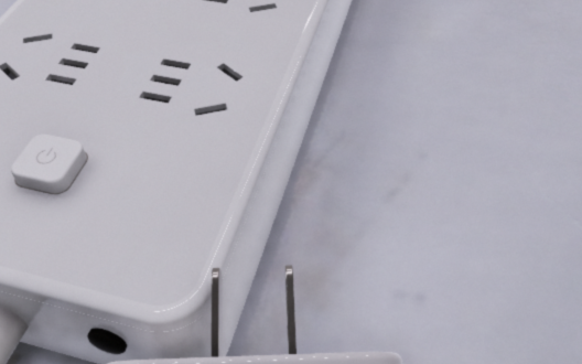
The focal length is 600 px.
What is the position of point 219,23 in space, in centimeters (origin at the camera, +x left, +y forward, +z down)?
(1.9, 16.1, -4.3)

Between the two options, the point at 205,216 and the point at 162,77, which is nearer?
the point at 205,216

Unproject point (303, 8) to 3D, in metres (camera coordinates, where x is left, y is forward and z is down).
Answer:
(-0.003, 0.165, -0.048)

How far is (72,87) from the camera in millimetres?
144

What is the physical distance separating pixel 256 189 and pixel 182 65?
44 mm

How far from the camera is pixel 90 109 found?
139 mm

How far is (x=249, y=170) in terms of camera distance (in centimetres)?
12.8

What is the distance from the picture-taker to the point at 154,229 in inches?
4.63

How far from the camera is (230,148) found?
0.431 feet

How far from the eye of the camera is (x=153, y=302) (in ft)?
0.35

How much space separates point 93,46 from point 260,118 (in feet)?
0.17

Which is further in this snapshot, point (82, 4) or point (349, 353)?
point (82, 4)

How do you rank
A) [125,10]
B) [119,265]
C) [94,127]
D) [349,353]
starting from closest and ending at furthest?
[349,353], [119,265], [94,127], [125,10]

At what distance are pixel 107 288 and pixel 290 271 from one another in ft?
0.11

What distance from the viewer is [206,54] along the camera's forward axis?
0.499 ft

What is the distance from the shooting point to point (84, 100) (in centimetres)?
14.1

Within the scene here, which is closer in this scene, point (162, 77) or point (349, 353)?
point (349, 353)

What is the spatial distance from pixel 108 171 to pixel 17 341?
38mm

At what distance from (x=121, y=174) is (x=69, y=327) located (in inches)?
1.27

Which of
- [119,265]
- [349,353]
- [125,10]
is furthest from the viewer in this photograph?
[125,10]

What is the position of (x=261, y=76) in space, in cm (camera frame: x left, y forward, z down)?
(0.7, 14.7, -2.6)

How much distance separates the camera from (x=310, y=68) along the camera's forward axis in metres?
0.16

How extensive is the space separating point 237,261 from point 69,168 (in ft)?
0.13
